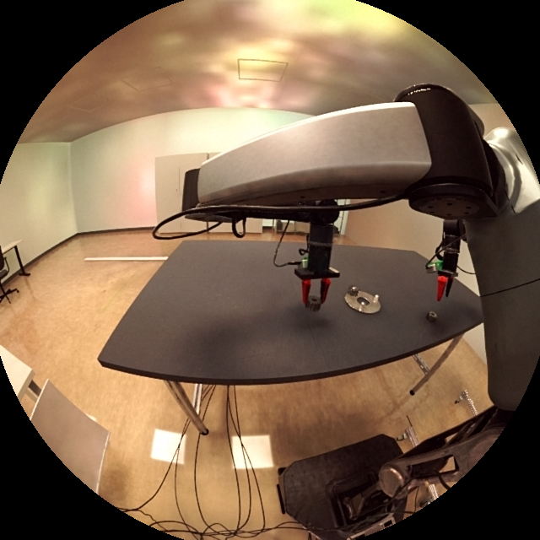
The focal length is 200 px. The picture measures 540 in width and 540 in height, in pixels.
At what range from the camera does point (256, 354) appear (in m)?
0.427

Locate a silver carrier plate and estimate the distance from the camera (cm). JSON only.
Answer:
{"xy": [373, 310], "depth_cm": 59.3}

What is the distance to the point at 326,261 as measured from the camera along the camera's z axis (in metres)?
0.451

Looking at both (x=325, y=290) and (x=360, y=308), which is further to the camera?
(x=360, y=308)

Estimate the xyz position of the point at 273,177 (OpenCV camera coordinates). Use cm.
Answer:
(0.4, -8.9, 17.4)

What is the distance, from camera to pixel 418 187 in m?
0.112

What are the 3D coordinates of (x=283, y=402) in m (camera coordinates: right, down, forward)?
(0.087, 0.878, 1.092)

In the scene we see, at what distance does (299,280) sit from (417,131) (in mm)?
685

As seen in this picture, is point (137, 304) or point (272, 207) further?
point (137, 304)

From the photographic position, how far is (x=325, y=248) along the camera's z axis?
440 millimetres

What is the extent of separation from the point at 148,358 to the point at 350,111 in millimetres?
555

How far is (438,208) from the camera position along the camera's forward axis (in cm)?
11.8

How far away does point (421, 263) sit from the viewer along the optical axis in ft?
3.551

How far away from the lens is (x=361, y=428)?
2.872ft

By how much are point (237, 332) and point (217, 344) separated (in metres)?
0.067

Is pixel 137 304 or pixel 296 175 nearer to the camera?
pixel 296 175

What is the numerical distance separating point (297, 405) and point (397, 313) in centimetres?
92.6

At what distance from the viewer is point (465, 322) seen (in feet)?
1.683
